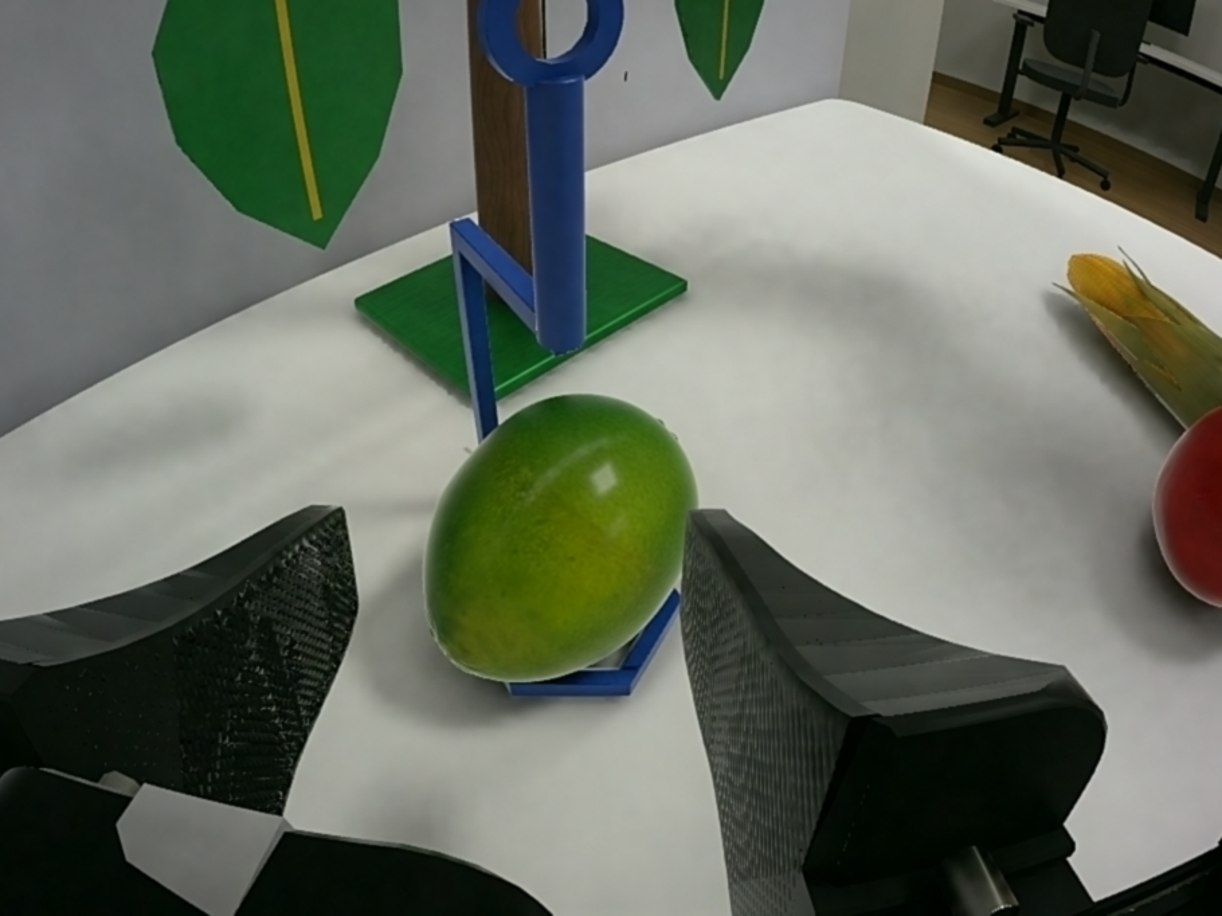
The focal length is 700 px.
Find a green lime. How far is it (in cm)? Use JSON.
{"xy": [502, 536], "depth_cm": 15.6}
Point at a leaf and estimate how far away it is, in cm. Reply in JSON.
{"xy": [282, 31], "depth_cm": 17.0}
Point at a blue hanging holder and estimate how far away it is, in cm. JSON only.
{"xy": [553, 313], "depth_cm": 13.2}
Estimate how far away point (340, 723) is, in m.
0.18
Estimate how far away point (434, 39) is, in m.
0.36
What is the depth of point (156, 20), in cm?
24.3
